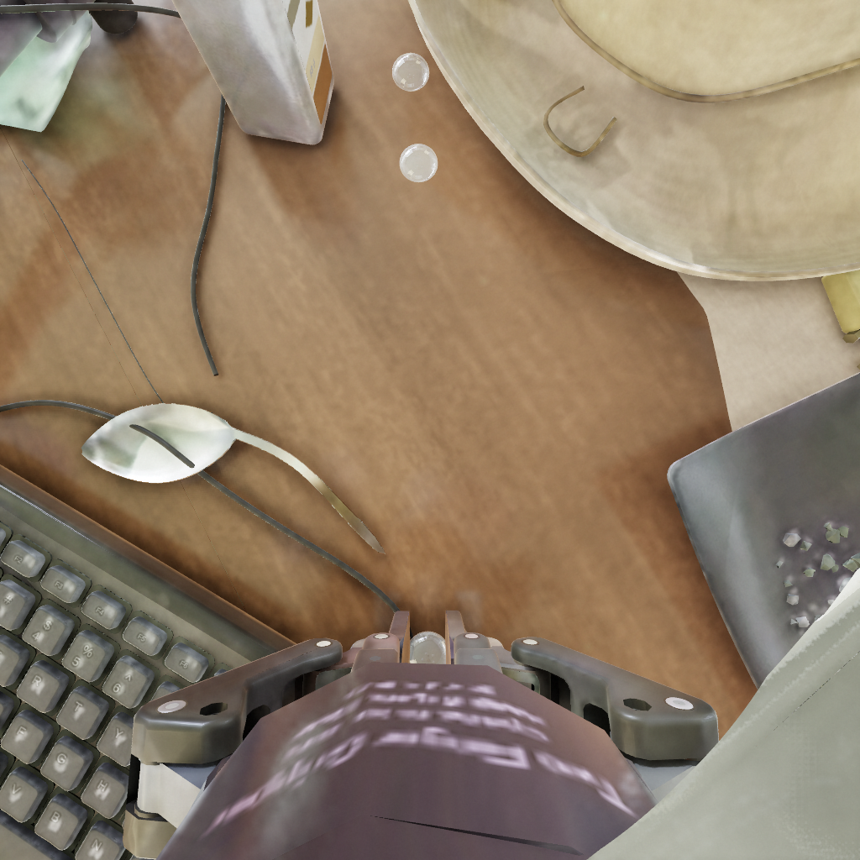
**With the gripper opened to 4 cm, will the glass gem at 417,70 fit between the fingers? Answer yes or no.**
Yes

**Please estimate how far the spoon at 118,449 lies from the glass gem at 417,70. Answer in cm. No need to be exact. Answer in a sentence.**
Measured point to point, the spoon at 118,449 and the glass gem at 417,70 are 23 cm apart.

